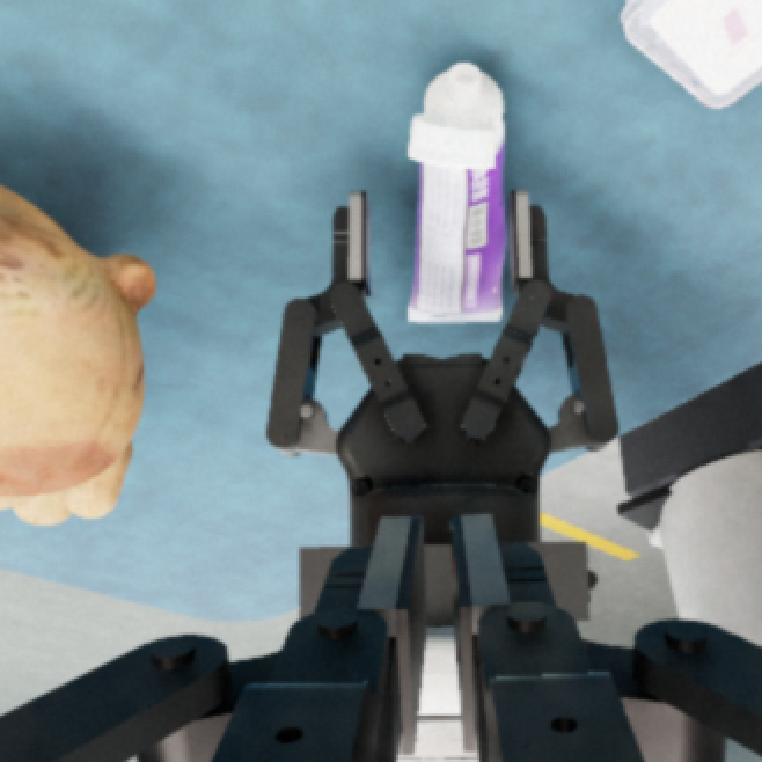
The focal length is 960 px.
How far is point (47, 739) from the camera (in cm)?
9.4
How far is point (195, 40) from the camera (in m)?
0.358
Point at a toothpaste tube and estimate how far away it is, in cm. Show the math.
Pixel: (448, 244)
Opposite edges: (417, 227), (506, 233)
Size in pixels = √((506 − 417)² + (233 − 227)²) = 89 px
Physical size ≈ 4.0 cm
Distance = focal length × physical size / size in pixels = 960 × 4.0 / 89 = 43.1 cm
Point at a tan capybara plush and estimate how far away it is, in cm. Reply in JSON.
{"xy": [22, 364], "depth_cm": 32.5}
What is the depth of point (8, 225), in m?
0.333
